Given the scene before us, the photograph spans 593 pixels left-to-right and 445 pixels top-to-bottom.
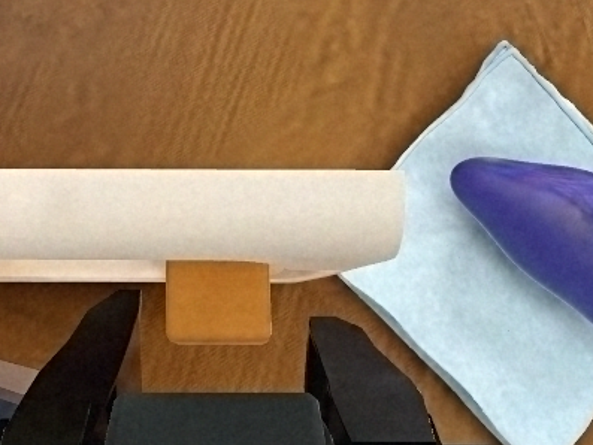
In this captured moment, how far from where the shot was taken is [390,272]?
0.791 feet

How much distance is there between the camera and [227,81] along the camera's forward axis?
0.258m

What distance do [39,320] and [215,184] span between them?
6.60 inches

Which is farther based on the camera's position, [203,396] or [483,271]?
[483,271]

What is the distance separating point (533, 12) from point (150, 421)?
230mm

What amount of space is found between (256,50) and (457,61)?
7.4 centimetres

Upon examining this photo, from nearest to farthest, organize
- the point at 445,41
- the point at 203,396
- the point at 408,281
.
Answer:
the point at 203,396 → the point at 408,281 → the point at 445,41

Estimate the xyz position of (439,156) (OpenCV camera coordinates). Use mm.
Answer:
(49, -23, 253)

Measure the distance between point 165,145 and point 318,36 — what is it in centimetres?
6.9

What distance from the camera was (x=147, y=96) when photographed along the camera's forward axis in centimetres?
25.5

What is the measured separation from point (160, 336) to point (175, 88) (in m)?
0.087

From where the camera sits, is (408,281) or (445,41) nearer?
(408,281)

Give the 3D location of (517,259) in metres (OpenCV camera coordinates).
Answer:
(0.066, 0.010, 0.228)

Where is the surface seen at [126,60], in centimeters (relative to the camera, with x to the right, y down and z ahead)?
(-6.2, -5.9, 25.5)

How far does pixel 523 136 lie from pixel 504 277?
0.048 m

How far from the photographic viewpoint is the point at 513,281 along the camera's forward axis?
251mm

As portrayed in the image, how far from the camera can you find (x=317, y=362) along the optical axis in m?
0.152

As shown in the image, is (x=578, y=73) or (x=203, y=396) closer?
(x=203, y=396)

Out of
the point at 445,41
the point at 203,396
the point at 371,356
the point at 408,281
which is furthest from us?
the point at 445,41

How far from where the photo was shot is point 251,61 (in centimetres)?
26.0

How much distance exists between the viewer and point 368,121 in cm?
26.1

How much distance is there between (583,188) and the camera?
0.713ft

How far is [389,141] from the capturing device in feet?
0.857
